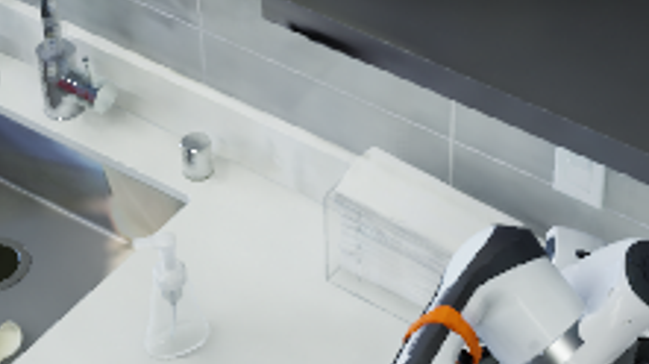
Determine whether the spot at [54, 315] is positioned farther from the camera than the spot at [626, 189]. (yes/no) yes
I'd like the distance from the camera to the clear soap pump bottle at [168, 309]. About 2.28 metres.
What's the distance from my viewpoint to the spot at [450, 157]? 2.33 metres from the camera.
What's the distance from my viewpoint to the spot at [201, 136]? The spot at [201, 136] sits about 2.55 metres away.
Straight-line distance, the spot at [512, 312] to the clear soap pump bottle at [168, 309]? Somewhere around 0.76 metres.
